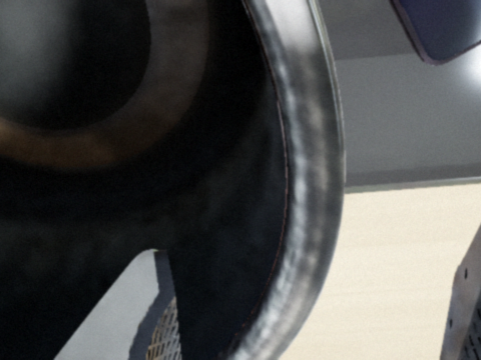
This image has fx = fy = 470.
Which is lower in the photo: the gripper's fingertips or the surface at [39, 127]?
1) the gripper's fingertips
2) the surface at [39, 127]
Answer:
1)
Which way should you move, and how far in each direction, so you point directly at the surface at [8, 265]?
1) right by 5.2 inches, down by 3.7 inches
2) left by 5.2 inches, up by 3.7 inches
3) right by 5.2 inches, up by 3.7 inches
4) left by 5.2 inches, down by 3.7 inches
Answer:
4)
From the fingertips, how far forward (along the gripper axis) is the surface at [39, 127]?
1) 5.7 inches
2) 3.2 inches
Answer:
1)
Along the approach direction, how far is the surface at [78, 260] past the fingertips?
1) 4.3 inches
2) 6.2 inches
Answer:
1)
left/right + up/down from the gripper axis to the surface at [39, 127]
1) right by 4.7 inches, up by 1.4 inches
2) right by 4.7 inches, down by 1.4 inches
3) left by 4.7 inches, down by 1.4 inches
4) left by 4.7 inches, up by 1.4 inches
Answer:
3)
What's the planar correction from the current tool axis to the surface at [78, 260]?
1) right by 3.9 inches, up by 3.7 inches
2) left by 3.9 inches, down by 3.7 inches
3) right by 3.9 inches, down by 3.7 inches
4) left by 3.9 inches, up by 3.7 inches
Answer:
2)
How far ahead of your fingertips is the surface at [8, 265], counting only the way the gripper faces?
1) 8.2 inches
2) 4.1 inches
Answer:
2)
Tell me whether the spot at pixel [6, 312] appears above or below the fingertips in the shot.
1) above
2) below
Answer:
2)
